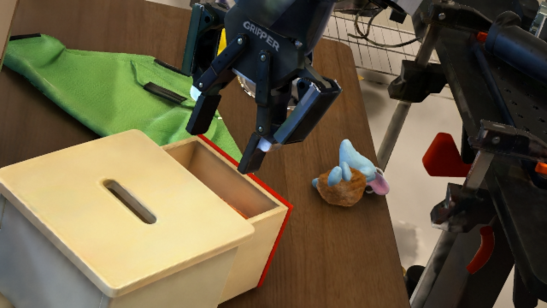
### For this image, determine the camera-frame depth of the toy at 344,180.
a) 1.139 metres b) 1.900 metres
a) 1.139 metres

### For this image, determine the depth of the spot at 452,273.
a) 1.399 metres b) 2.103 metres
a) 1.399 metres

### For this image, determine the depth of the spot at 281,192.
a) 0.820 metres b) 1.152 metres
b) 1.152 metres

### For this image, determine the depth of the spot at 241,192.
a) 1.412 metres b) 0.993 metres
b) 0.993 metres

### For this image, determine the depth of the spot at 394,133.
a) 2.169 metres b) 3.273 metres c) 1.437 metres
c) 1.437 metres

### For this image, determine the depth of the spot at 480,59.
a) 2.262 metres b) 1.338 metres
b) 1.338 metres

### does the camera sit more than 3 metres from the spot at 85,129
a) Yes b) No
b) No

